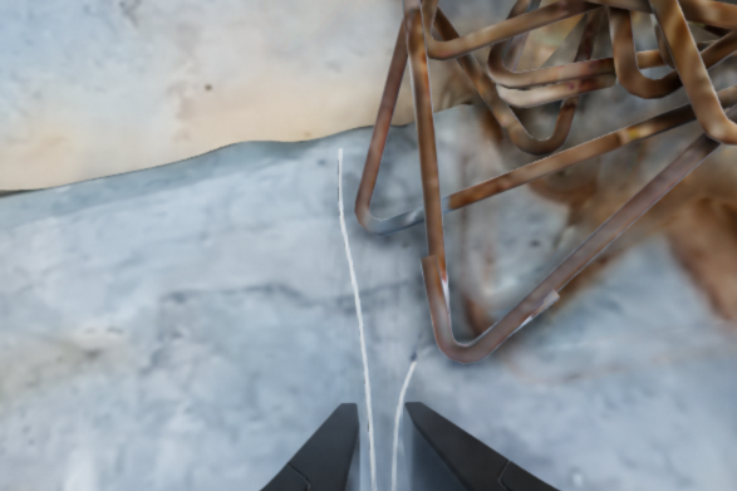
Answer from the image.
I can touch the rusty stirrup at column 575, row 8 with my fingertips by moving 0.06 meters right, 0.10 meters up and 0.06 meters forward.
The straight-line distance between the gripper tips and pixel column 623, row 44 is 0.12 meters.
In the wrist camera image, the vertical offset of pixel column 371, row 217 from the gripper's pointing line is 0.04 meters up.
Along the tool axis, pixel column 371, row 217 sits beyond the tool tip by 0.06 meters.
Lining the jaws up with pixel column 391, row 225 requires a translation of 0.01 meters right and 0.04 meters up.
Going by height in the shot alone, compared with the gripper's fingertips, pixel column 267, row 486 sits lower.
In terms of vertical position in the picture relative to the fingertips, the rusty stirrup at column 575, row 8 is further up.
